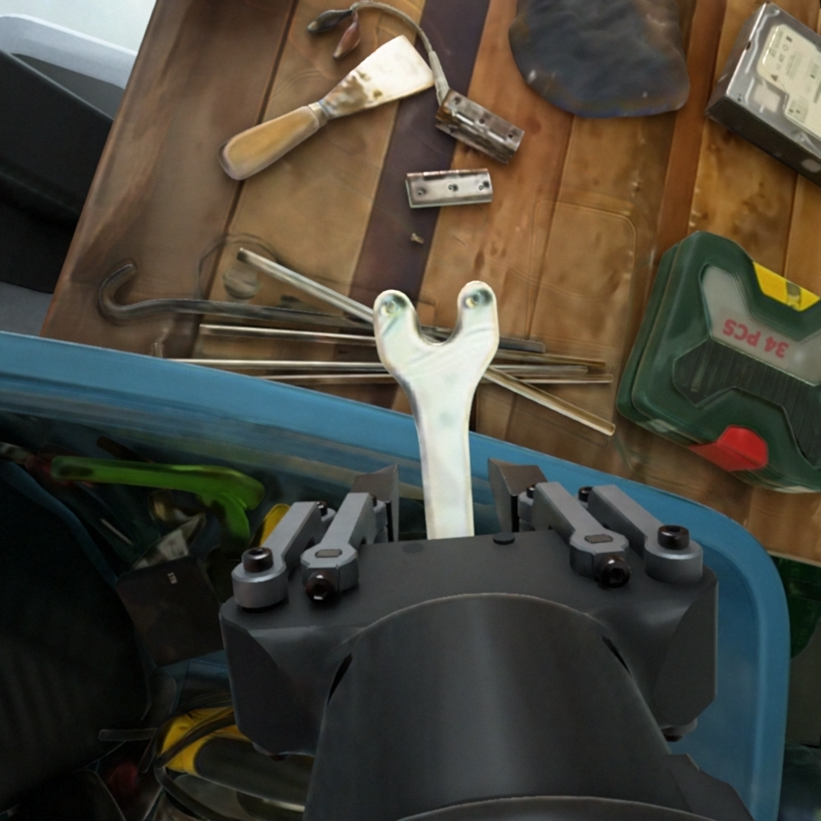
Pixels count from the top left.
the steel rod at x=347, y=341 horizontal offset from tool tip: left by 5.6 cm
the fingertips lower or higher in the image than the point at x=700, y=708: higher
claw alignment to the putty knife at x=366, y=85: left by 4.6 cm, then up by 20.6 cm
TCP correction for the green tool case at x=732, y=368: right by 22.1 cm, then up by 0.2 cm
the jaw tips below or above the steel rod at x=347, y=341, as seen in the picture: below
